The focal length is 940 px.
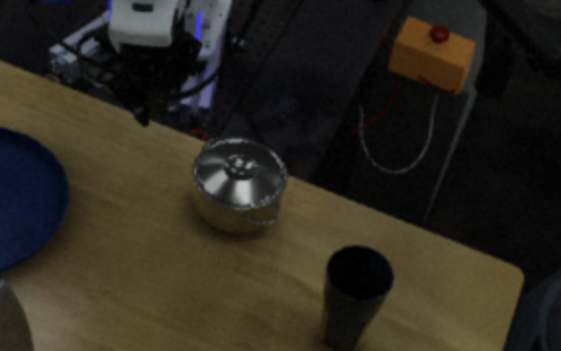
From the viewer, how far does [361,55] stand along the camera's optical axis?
159.5cm

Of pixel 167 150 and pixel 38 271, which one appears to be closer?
pixel 38 271

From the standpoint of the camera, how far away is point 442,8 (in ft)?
6.899

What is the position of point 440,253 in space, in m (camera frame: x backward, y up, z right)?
(-1.223, -0.103, 0.210)

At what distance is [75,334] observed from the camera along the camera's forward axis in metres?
1.083

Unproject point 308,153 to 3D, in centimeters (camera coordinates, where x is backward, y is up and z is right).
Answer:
(-143.5, 3.3, 4.4)

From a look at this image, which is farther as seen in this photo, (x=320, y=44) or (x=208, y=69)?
(x=320, y=44)

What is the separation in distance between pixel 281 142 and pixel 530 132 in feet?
4.442

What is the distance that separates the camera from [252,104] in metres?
1.490

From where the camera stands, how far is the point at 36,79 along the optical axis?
1.347 metres

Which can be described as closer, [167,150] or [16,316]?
[16,316]

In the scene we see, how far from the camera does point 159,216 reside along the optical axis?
3.969 ft

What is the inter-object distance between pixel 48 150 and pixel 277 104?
0.405 m

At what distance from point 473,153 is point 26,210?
158.0 cm

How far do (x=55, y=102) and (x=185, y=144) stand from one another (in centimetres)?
19.3

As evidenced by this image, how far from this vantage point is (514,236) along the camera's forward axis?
7.690 ft

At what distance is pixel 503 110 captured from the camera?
8.687 ft
